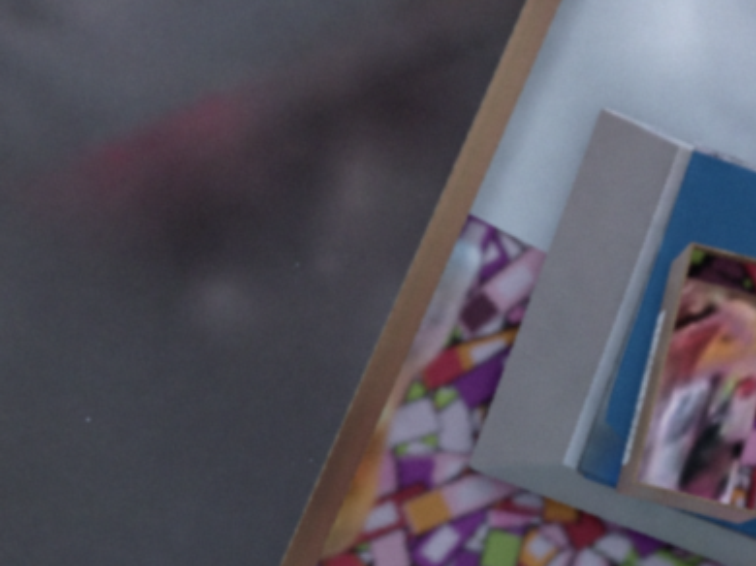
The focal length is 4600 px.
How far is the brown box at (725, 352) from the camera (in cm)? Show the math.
True size ~ 21.1 cm
Edges: (686, 511), (749, 256)
Size in pixels = sqrt((749 - 686)**2 + (511 - 256)**2) = 263 px
Depth = focal length * true size / size in pixels = 4600 * 21.1 / 263 = 369.0 cm
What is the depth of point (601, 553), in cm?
387.4
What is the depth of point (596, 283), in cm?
385.3
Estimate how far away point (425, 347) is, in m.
3.893
